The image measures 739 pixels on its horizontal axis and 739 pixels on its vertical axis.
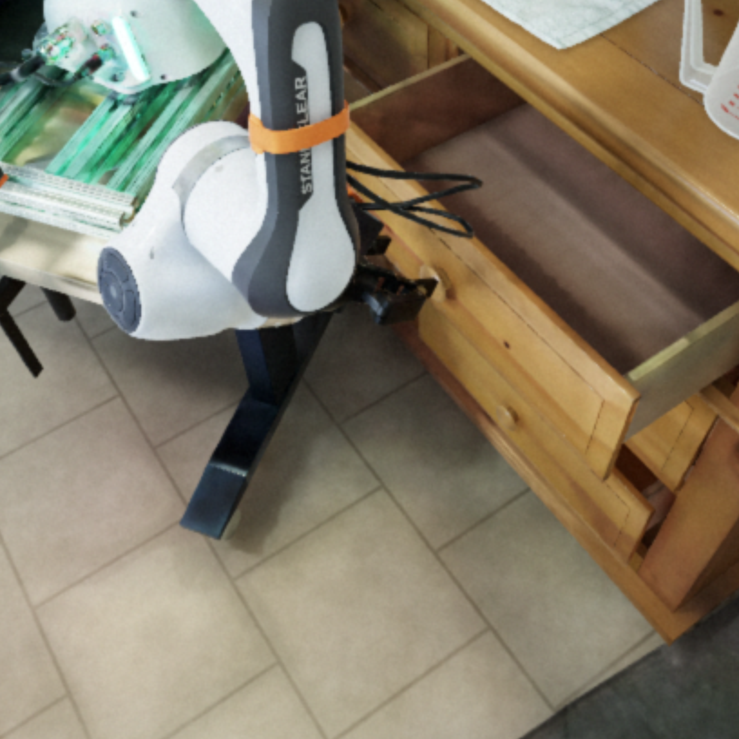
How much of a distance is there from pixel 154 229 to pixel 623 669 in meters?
1.083

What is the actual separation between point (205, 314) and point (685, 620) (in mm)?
991

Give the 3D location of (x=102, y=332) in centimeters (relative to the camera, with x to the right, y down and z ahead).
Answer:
(-54.9, -7.9, 181.6)

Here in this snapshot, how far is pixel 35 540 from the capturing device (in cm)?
156.4

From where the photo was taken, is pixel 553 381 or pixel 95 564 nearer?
pixel 553 381

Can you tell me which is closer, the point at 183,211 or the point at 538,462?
the point at 183,211

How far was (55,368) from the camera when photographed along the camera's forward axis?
5.806 feet

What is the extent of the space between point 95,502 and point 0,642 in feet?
0.879

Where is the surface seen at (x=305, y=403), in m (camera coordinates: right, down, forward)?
(-0.123, 0.062, 1.698)

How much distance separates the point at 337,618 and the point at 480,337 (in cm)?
68.8

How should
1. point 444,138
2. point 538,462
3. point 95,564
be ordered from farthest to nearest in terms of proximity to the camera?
1. point 95,564
2. point 538,462
3. point 444,138

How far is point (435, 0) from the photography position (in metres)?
0.975

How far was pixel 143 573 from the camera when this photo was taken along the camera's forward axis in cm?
152.1

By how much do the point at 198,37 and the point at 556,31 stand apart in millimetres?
388

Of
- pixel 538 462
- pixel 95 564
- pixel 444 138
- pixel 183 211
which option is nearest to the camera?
pixel 183 211

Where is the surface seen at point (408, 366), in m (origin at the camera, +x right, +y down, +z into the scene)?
(0.077, -0.008, 1.734)

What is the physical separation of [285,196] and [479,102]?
2.239 ft

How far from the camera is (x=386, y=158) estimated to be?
97.2cm

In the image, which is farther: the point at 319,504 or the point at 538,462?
the point at 319,504

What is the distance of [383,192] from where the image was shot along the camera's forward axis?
0.995 m

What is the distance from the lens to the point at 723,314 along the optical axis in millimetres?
851

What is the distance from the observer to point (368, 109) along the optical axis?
1061 millimetres

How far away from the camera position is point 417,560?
4.956ft
